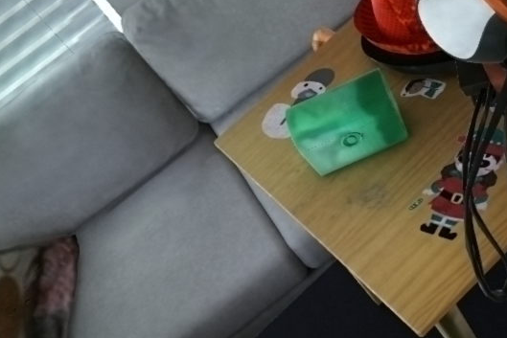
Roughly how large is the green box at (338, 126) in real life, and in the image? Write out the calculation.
Actual size ≈ 13.8 cm
Endpoints: (296, 146), (395, 101)
Size in the image = √((395 − 296)² + (146 − 101)²) = 109 px
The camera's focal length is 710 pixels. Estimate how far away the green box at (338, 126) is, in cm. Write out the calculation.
Depth = focal length × actual size ÷ size in the image = 710 × 13.8 ÷ 109 = 89.9 cm
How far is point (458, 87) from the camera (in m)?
0.952
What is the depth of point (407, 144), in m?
0.925
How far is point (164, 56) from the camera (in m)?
1.905
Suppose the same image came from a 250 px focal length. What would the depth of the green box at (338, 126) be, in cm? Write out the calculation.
Depth = focal length × actual size ÷ size in the image = 250 × 13.8 ÷ 109 = 31.7 cm
